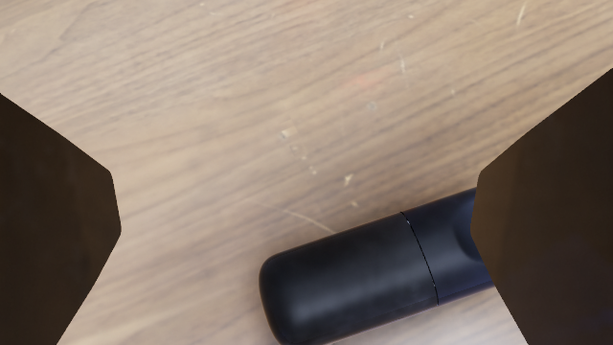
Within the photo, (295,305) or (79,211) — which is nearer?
(79,211)

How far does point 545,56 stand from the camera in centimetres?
27.6

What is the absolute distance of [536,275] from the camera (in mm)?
68

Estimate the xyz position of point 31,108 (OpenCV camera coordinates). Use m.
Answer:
(-0.137, -0.032, 0.276)

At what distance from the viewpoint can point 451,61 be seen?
0.28 metres

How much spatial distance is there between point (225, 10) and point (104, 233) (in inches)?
9.03

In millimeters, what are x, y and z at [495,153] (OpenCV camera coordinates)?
(88, -9, 257)

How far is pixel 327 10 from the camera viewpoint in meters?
0.29

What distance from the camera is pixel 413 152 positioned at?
259 millimetres

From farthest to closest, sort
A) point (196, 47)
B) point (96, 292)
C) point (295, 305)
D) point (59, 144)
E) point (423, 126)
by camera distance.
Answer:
point (196, 47)
point (423, 126)
point (96, 292)
point (295, 305)
point (59, 144)

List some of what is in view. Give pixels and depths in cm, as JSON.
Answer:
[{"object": "battery cover", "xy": [303, 283], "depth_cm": 21.7}, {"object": "remote control", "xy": [442, 217], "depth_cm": 22.6}]

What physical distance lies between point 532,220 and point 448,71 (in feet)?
0.71

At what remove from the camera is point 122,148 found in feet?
0.87

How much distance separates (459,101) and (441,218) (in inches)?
2.78

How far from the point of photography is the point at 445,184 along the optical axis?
25.3 cm

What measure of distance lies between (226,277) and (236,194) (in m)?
0.04

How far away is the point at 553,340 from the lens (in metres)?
0.06

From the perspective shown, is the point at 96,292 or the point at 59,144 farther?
the point at 96,292
